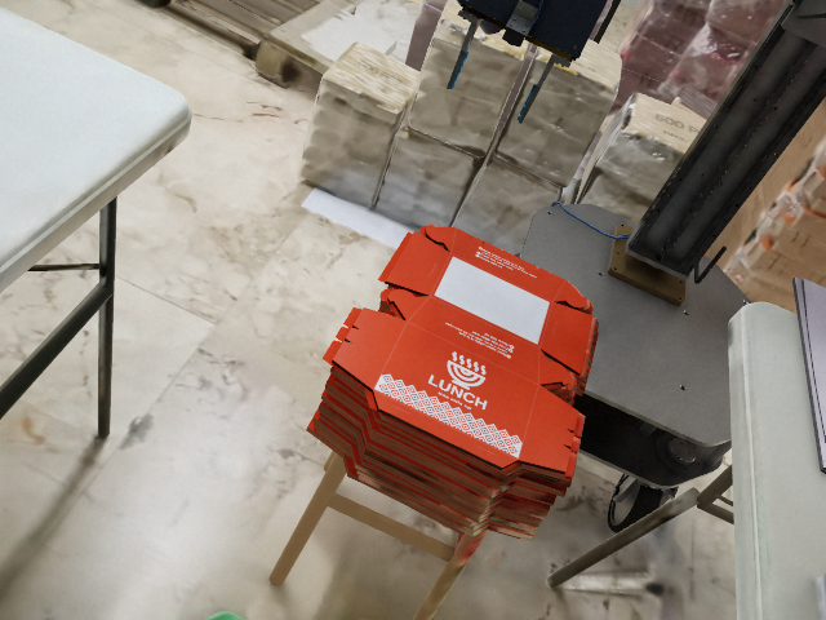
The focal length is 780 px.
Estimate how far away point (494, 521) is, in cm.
103.0
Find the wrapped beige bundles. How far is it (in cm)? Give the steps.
Position in the image: (351, 131)
Opposite edges: (327, 192), (382, 52)
Apparent span = sqrt((382 - 327)**2 + (192 - 52)**2) = 150 px
Real span ~ 40.6 cm
Depth = focal length * real span / apparent span = 780 * 40.6 / 150 = 211.1 cm
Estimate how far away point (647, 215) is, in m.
1.569
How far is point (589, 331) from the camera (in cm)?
116.0
